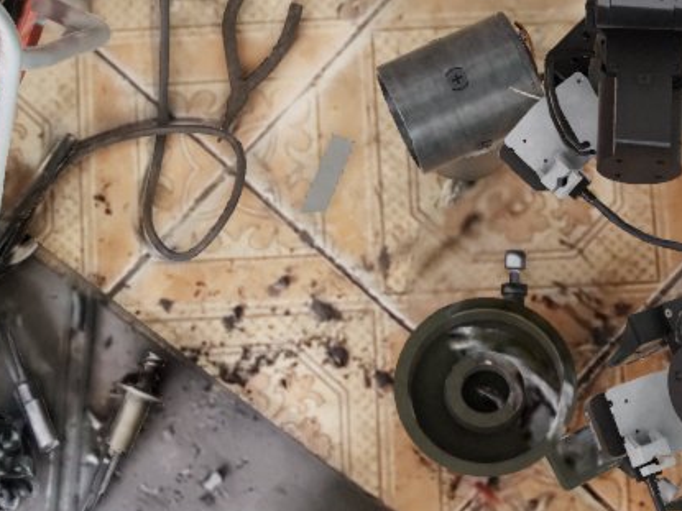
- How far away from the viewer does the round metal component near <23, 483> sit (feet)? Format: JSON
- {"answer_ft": 10}
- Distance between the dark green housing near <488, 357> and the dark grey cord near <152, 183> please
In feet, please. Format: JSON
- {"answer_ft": 1}
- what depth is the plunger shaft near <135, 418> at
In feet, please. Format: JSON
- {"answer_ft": 9}
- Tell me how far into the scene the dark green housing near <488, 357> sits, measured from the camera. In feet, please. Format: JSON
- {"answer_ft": 9}
